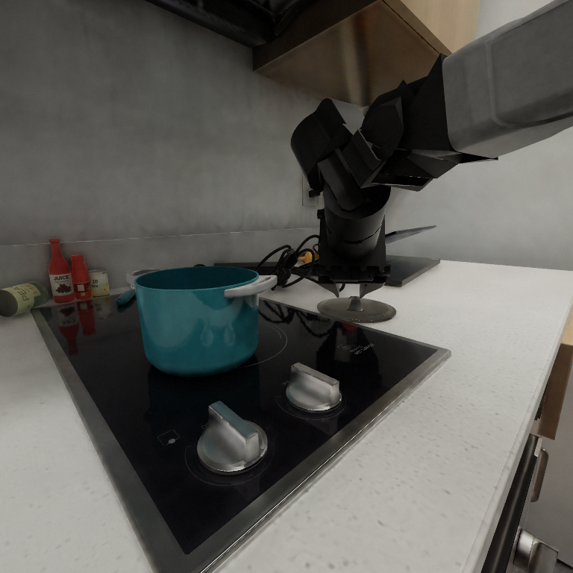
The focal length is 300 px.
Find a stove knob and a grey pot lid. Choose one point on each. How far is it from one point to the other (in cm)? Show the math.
Stove knob: pixel (324, 398), depth ≈ 21.0 cm
Grey pot lid: pixel (362, 306), depth ≈ 43.1 cm
Gap in the image plane ≈ 11.3 cm
Depth gap = 43.1 - 21.0 = 22.1 cm
Straight-line distance = √(gap in the image plane² + depth gap²) = √(11.3² + 22.1²) = 24.8 cm
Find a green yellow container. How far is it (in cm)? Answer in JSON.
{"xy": [20, 299], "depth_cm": 44.4}
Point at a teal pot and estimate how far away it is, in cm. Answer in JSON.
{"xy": [211, 328], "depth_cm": 23.9}
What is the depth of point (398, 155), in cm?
20.9
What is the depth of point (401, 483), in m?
0.158
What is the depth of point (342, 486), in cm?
15.8
